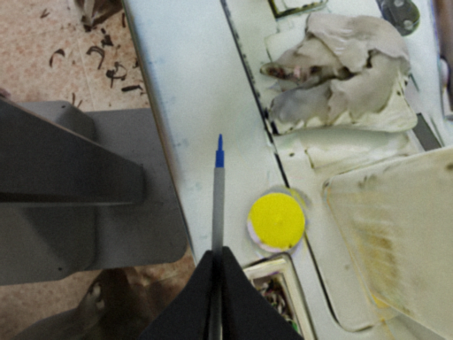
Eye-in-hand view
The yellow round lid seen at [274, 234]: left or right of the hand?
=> right
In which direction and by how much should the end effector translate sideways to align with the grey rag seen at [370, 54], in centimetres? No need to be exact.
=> right: 15
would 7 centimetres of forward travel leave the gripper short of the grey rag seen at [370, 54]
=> Yes
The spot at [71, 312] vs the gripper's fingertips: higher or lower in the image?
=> Lower
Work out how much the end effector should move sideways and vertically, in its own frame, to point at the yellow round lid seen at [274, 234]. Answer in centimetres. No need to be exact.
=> right: 5, down: 6
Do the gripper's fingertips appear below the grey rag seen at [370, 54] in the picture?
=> Yes
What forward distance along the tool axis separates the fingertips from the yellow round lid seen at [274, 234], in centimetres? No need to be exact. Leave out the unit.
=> 9
